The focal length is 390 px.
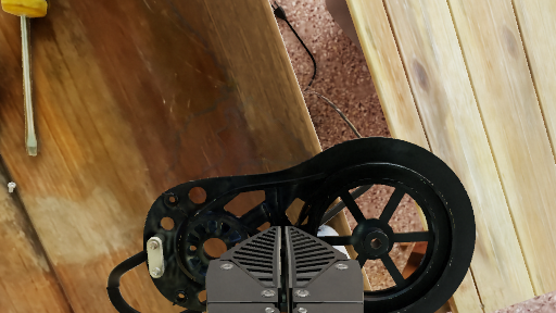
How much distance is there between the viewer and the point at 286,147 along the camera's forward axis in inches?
11.82

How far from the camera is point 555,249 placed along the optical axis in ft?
2.22

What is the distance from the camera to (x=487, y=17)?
61.6 cm

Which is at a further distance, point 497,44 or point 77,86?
point 497,44

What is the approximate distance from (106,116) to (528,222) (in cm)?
68.6

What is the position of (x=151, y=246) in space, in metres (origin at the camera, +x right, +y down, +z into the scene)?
(-0.066, 0.047, 0.205)

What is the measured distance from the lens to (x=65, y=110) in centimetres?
29.3

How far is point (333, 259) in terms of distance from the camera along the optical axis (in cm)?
16.5

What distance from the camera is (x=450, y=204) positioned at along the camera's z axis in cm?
21.2

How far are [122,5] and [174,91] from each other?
0.07 metres

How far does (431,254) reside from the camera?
21.4cm

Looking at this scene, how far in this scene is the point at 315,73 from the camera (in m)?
1.01

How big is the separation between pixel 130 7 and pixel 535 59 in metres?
0.63

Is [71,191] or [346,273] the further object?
[71,191]

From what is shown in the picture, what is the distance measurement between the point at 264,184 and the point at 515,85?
59.3 cm

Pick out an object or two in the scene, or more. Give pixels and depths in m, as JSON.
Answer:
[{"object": "long black cord", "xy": [116, 296], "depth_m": 0.222}]

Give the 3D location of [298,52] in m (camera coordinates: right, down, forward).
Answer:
(0.053, -0.273, 1.027)
